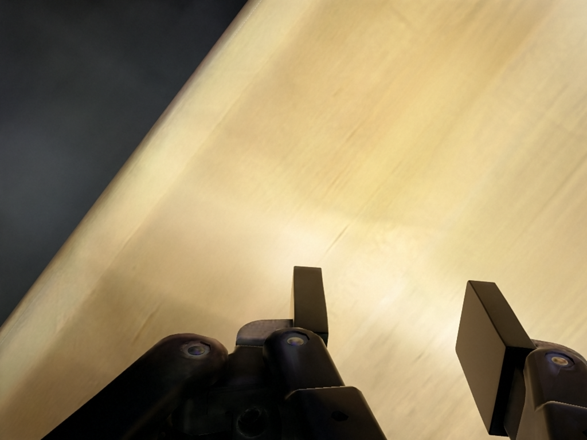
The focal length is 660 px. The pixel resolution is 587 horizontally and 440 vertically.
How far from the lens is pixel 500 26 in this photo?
272mm

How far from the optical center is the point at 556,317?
29.5 cm

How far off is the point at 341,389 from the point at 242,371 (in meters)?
0.026

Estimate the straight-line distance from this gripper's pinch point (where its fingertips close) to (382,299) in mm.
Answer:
114

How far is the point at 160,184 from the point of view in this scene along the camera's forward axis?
0.898ft

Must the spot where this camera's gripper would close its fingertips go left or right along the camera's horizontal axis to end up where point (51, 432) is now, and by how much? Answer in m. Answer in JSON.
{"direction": "left", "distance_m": 0.060}

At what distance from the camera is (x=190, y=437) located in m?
0.126

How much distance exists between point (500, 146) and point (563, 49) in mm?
47

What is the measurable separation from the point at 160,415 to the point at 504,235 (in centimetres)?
21.5

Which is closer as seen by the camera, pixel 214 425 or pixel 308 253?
pixel 214 425

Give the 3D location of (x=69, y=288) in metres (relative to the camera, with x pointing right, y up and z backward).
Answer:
(-0.094, -0.029, -0.279)

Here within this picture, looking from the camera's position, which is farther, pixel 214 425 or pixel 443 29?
pixel 443 29

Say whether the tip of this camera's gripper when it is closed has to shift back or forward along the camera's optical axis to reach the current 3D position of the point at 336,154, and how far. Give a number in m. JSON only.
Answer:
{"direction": "forward", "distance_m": 0.101}

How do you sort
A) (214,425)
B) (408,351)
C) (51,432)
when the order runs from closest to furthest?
(51,432) < (214,425) < (408,351)

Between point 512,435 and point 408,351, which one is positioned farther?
point 408,351

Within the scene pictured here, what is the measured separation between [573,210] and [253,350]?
0.668 ft

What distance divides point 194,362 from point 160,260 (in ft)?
0.549

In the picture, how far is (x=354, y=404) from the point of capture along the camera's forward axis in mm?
102

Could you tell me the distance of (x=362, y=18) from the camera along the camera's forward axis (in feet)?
0.878

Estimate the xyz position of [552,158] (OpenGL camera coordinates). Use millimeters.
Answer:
(111, 26, -283)

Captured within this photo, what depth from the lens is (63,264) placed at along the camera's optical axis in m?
0.277

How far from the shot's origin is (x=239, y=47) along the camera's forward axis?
0.874 ft

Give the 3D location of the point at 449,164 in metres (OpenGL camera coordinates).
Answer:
(0.066, 0.023, -0.280)

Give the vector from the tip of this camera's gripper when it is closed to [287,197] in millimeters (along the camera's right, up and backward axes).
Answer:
(-28, 33, -102)

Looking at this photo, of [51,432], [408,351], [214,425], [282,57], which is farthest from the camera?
[408,351]

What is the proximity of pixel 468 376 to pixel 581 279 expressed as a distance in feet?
0.509

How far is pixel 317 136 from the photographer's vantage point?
275 millimetres
